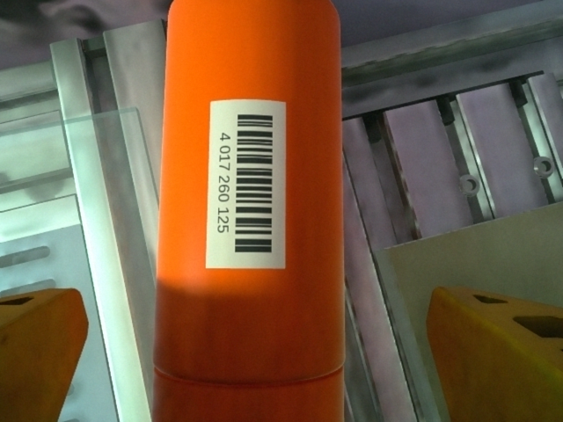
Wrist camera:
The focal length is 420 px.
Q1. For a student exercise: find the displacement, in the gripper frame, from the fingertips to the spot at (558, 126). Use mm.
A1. right by 113, up by 20 and forward by 82

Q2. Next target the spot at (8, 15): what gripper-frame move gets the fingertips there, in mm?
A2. left by 78, up by 60 and forward by 64

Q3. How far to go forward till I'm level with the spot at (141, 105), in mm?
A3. 66

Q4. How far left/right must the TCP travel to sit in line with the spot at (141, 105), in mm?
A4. left by 42

